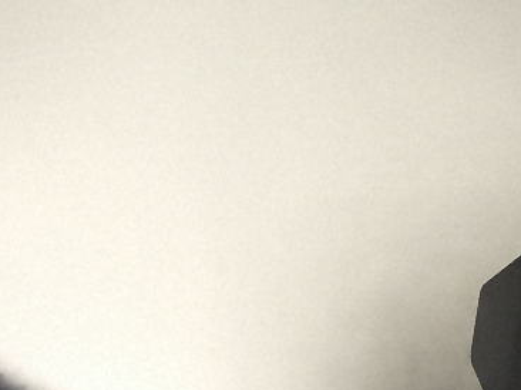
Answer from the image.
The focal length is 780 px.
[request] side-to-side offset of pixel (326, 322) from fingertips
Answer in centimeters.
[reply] Estimate: 4.2 centimeters right.
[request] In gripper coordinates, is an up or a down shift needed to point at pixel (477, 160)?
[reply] The gripper should go down.
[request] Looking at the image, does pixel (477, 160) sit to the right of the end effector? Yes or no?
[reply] yes
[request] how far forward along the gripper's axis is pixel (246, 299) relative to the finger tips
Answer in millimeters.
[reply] Roughly 223 millimeters.
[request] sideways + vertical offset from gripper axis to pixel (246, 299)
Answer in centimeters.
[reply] It's 0.6 centimeters right and 12.6 centimeters down.
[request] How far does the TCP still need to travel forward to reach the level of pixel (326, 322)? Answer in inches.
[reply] Approx. 8.4 inches.
